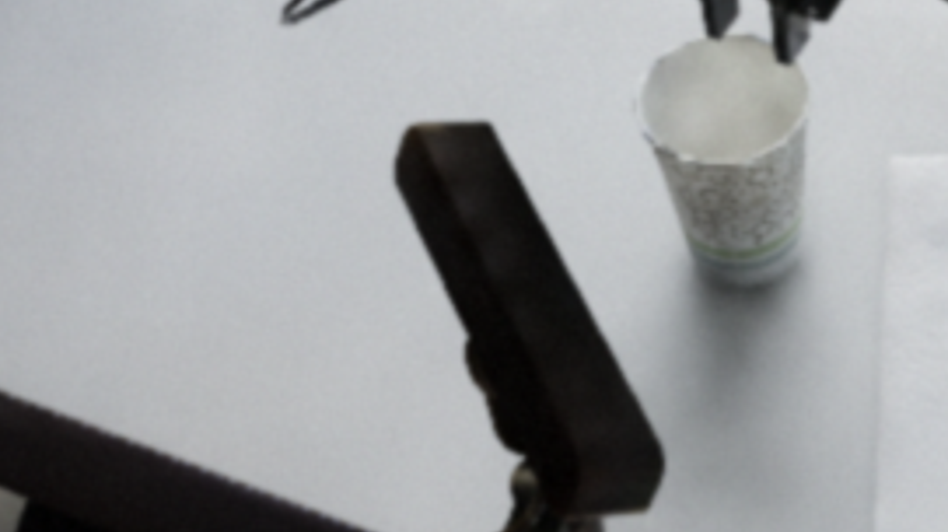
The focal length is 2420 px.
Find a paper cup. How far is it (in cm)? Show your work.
Position in the image: (746, 204)
Opposite edges: (657, 159), (803, 159)
Span in pixels = 803 - 657 = 146 px
True span ~ 7.3 cm
Distance from the camera = focal length * true span / span in pixels = 2420 * 7.3 / 146 = 121.0 cm
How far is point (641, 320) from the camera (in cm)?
126.4
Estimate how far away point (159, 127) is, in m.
1.43
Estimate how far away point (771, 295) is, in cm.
125.9
